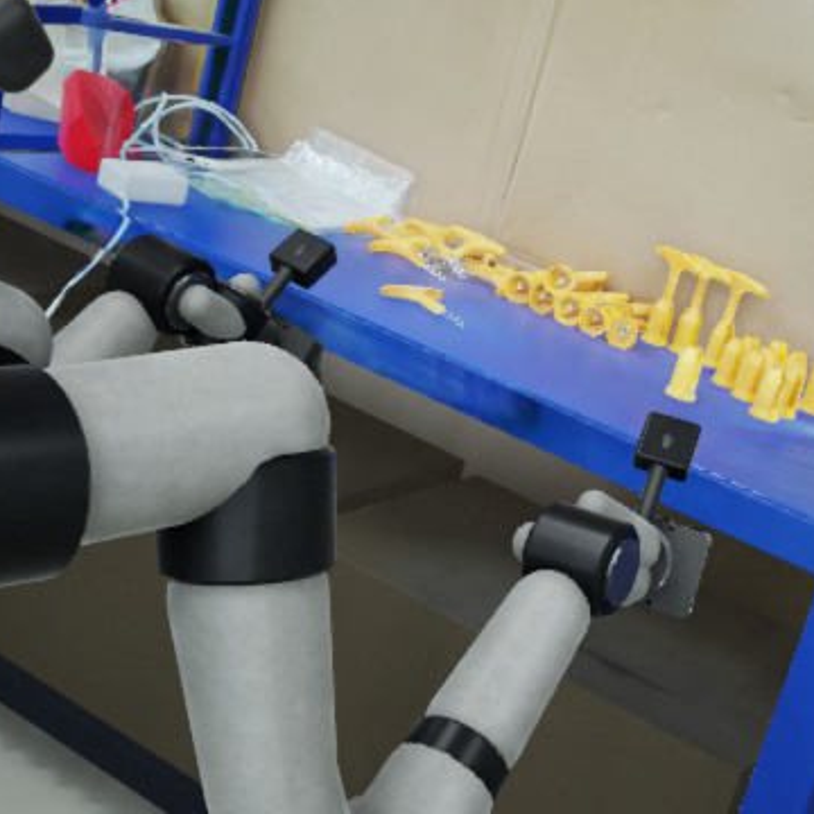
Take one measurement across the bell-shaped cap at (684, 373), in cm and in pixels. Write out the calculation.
True size ≈ 5.7 cm
Edge pixels: (679, 399), (690, 346)
Size in the image = √((690 - 679)² + (399 - 346)²) = 54 px
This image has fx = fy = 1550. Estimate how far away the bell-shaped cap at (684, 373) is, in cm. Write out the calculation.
Distance from the camera = focal length · true size / size in the image = 1550 · 5.7 / 54 = 163.6 cm
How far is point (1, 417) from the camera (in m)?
0.641
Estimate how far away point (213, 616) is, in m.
0.743
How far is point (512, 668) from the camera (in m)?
0.925
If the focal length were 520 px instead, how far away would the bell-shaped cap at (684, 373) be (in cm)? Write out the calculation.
Distance from the camera = focal length · true size / size in the image = 520 · 5.7 / 54 = 54.9 cm
